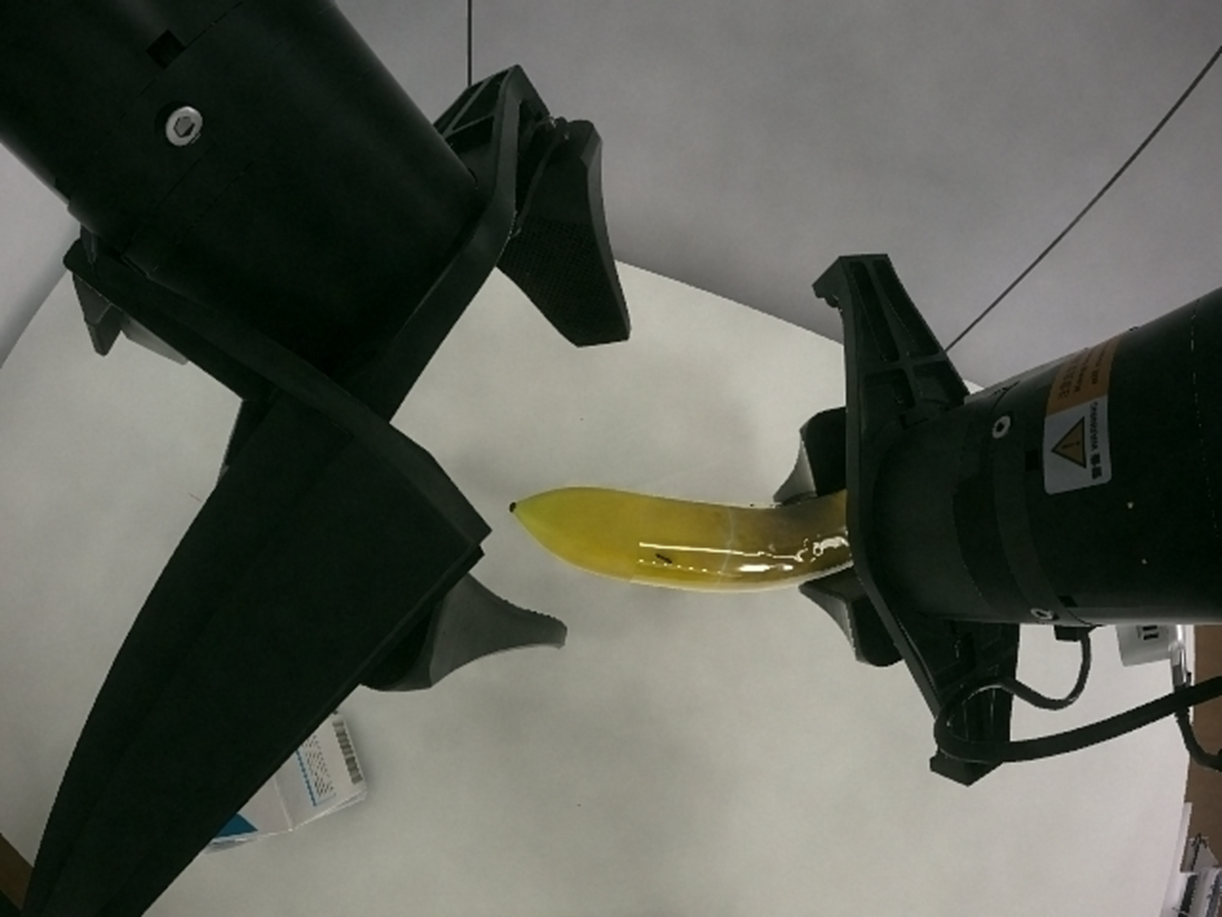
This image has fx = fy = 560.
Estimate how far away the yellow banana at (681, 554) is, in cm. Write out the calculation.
Physical size ≈ 3.3 cm
Edges: (681, 498), (681, 588)
Size in pixels = 588 - 498 = 90 px
Distance = focal length · physical size / size in pixels = 560 · 3.3 / 90 = 20.5 cm
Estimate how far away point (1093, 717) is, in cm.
30.4
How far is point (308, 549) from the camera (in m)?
0.07
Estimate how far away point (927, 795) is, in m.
0.27
